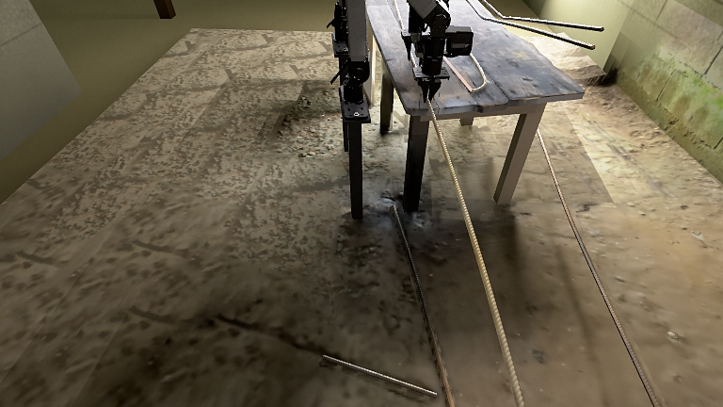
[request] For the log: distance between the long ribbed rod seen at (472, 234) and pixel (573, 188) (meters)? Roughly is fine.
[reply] 1.1
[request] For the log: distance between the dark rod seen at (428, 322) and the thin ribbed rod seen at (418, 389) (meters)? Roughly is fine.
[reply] 0.2
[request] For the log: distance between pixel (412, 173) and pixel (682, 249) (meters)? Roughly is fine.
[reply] 1.1
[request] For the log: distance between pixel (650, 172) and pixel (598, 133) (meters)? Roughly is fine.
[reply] 0.3
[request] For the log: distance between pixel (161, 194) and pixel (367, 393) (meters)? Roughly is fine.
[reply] 1.2
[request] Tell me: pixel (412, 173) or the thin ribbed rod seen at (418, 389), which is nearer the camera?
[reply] thin ribbed rod seen at (418, 389)
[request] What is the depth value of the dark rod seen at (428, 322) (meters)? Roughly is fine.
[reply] 1.2
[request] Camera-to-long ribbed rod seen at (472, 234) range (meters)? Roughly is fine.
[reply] 0.8
